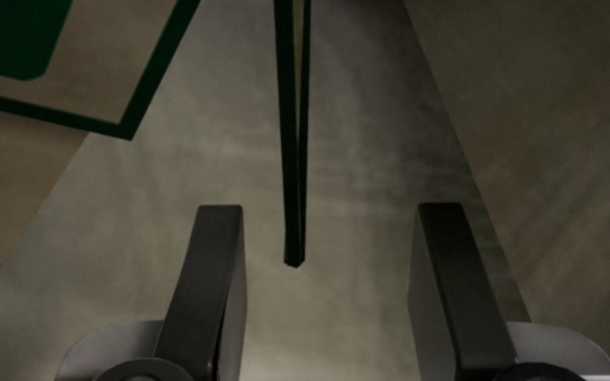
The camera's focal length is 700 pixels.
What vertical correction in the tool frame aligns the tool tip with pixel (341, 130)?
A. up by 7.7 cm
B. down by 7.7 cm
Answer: B
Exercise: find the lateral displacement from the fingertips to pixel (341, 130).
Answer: right by 1.5 cm
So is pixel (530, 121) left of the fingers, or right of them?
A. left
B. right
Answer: B
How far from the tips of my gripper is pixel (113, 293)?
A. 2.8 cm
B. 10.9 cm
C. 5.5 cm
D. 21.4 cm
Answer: B
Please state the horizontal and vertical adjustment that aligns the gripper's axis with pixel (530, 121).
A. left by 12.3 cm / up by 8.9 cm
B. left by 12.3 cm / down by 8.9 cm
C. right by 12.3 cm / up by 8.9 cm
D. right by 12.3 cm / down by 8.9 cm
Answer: D
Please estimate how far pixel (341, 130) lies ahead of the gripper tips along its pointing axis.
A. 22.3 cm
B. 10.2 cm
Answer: A
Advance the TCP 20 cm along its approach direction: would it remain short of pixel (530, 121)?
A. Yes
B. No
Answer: A
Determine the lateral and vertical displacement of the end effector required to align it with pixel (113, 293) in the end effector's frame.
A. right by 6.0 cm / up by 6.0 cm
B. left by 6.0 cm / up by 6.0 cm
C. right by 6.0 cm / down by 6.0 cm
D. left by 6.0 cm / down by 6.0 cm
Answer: D
